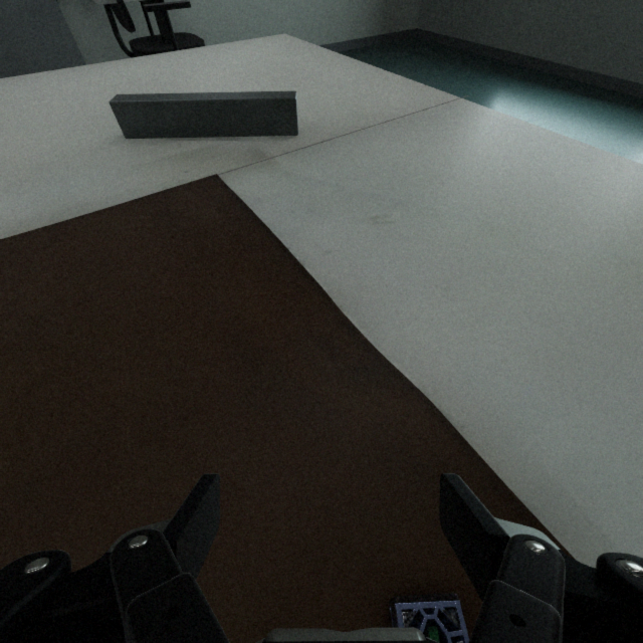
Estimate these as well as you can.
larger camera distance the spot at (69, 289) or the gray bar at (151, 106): The gray bar at (151, 106)
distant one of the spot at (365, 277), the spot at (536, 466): The spot at (365, 277)
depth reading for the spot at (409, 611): 7 inches
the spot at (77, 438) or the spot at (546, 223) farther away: The spot at (546, 223)
